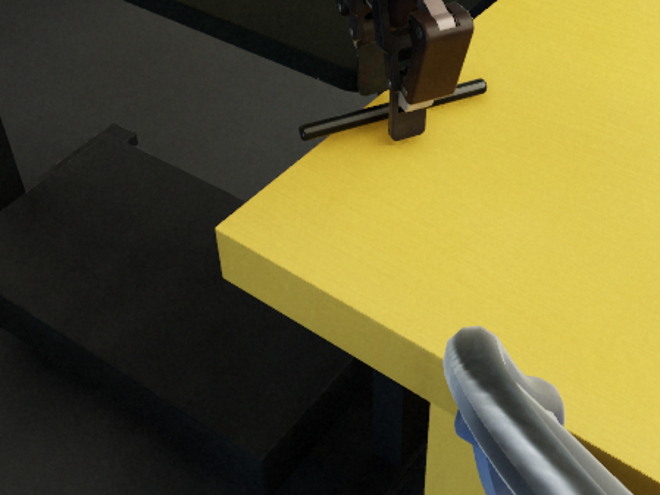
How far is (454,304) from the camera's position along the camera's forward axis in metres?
0.500

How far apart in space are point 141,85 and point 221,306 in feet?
3.078

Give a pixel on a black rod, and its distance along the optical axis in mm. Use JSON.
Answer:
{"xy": [340, 125], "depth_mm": 594}

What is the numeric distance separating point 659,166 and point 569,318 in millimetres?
133

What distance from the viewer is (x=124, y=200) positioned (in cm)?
174.6

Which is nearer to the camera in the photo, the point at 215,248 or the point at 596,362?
the point at 596,362

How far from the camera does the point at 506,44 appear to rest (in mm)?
662

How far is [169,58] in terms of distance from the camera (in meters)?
2.405

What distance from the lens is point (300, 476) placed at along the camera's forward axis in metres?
1.568

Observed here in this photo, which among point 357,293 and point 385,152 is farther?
point 385,152

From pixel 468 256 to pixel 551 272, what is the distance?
0.044 m

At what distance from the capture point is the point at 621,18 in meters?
0.680

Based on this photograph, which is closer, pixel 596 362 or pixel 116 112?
pixel 596 362

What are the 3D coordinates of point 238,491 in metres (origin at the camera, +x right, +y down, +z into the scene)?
(-0.143, 0.382, 1.553)

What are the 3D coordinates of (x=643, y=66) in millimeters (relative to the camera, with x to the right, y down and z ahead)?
(201, -116, 640)

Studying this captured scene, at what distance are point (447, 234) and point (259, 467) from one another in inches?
35.69

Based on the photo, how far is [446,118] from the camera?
0.608 m

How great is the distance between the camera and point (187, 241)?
1667mm
